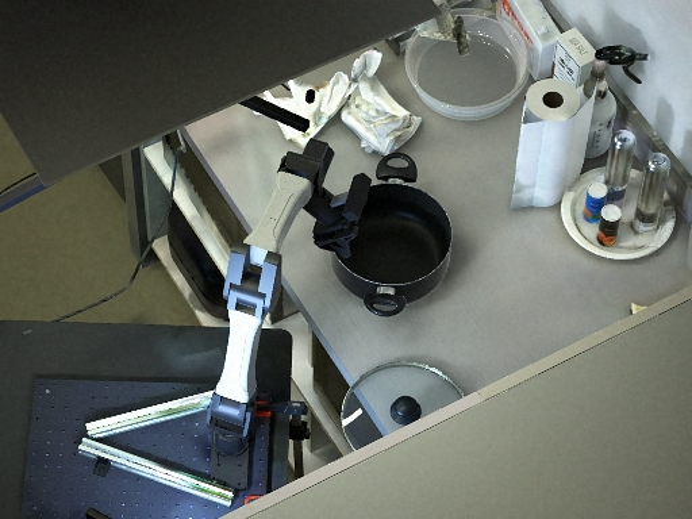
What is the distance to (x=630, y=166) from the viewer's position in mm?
4650

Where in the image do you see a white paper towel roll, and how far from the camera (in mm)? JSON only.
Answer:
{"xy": [564, 129], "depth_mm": 4557}

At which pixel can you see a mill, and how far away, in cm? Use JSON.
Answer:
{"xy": [619, 179], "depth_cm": 466.5}

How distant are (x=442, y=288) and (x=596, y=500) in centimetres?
171.9

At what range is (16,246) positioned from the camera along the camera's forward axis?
5.801 meters

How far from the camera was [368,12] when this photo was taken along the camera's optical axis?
259.4 cm

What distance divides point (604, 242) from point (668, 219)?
5.66 inches

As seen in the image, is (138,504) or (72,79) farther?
(138,504)

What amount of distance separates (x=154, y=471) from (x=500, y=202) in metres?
0.933

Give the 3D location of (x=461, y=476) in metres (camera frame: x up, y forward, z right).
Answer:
(-0.276, 2.965, 0.147)

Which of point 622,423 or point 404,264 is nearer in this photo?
point 622,423

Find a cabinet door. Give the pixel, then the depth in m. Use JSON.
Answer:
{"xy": [548, 365], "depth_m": 3.060}

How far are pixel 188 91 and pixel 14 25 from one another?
0.216 metres

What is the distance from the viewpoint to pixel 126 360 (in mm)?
4562

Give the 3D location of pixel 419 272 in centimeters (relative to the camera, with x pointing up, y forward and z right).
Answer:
(-2.6, 466.2, 14.7)

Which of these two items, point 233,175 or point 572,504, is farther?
point 233,175

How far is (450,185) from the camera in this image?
4787 millimetres

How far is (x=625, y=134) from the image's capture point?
4.592 meters

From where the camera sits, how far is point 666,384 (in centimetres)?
304.8

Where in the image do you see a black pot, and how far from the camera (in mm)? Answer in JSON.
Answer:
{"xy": [408, 237], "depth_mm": 4709}

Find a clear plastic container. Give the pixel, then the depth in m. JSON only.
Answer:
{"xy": [465, 87], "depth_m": 4.911}

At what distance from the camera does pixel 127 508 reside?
4.367 metres
